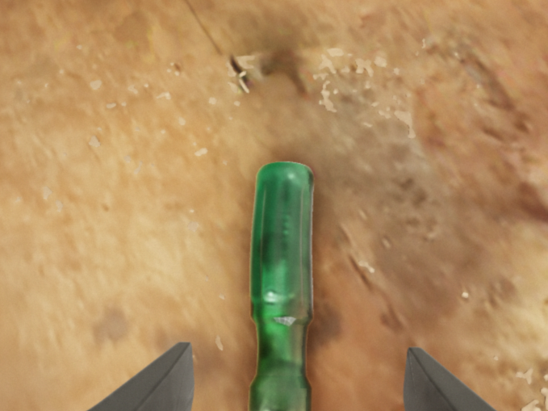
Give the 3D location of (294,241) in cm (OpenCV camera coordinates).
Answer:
(0.8, 1.4, 18.6)

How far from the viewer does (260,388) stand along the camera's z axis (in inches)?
6.82

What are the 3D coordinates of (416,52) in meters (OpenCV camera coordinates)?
(0.072, -0.077, 0.234)

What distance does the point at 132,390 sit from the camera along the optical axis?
85mm

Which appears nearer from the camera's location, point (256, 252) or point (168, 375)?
point (168, 375)

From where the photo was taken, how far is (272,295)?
7.09 inches

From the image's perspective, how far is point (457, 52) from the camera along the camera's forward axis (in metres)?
0.232

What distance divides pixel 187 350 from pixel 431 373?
0.166ft

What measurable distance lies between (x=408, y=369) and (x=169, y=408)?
5.1 cm

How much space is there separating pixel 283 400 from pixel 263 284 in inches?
1.55

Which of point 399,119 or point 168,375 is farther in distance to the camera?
point 399,119

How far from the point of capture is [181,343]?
0.358 feet

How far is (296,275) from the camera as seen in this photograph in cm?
18.2

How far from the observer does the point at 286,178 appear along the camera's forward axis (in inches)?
7.56

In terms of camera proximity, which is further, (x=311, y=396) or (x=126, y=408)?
(x=311, y=396)

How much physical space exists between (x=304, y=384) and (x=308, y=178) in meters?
0.077

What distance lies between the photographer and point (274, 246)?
185 mm
